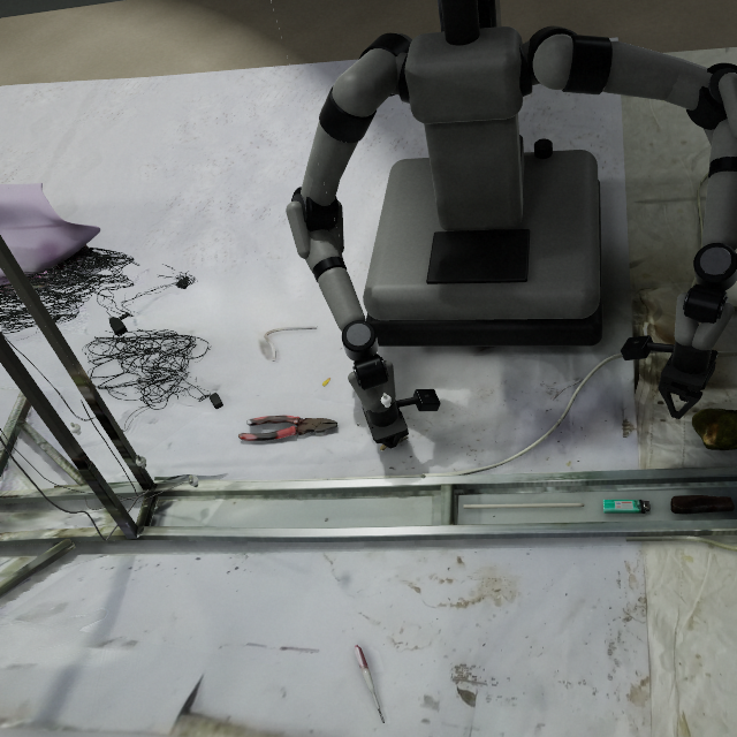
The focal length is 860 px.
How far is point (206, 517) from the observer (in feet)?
5.517

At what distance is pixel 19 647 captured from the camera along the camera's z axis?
1585 millimetres

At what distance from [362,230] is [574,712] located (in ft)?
4.104

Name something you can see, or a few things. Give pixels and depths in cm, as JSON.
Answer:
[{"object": "dark brown block", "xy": [706, 506], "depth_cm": 148.9}, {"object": "green lighter", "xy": [635, 507], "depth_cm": 152.3}, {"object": "red handled pliers", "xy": [301, 425], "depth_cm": 177.4}]

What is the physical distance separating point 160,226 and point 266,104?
57.1 centimetres

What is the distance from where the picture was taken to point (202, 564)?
1626 millimetres

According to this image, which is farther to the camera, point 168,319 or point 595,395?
point 168,319

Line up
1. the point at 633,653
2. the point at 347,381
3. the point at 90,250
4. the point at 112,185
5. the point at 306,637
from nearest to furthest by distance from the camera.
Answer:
the point at 633,653 → the point at 306,637 → the point at 347,381 → the point at 90,250 → the point at 112,185

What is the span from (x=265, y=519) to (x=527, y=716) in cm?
60.3

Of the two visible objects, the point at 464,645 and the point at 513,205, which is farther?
the point at 513,205

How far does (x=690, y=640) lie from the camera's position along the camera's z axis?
1.372m

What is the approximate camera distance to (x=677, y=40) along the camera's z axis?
2439mm

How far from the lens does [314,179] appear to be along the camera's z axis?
1.588m

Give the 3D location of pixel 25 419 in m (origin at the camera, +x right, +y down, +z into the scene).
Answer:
(-0.780, 0.117, 1.952)

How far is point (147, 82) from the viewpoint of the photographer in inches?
111.50

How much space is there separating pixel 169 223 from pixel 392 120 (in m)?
0.692

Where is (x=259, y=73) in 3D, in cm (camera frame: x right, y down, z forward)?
(-34.7, -94.3, 273.9)

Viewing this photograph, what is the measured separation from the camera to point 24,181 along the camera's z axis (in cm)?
258.7
